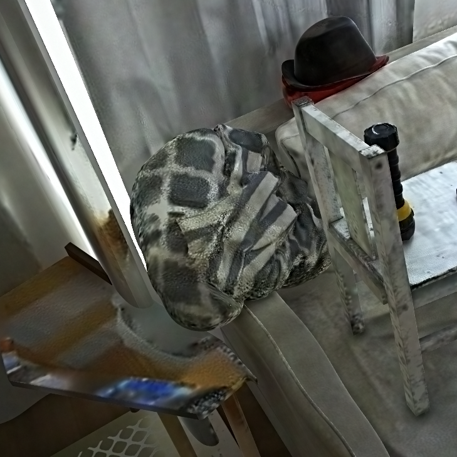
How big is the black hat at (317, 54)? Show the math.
True size: about 19.4 cm
Edges: (282, 64), (366, 41)
Size in the image = sqrt((366 - 282)^2 + (64 - 41)^2) = 87 px
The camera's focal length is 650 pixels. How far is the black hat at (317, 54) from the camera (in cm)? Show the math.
Depth = focal length * true size / size in the image = 650 * 19.4 / 87 = 144.9 cm
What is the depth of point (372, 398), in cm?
121.7
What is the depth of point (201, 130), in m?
1.325
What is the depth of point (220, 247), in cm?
114.4
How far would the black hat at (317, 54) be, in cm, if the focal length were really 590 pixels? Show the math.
Depth = focal length * true size / size in the image = 590 * 19.4 / 87 = 131.6 cm
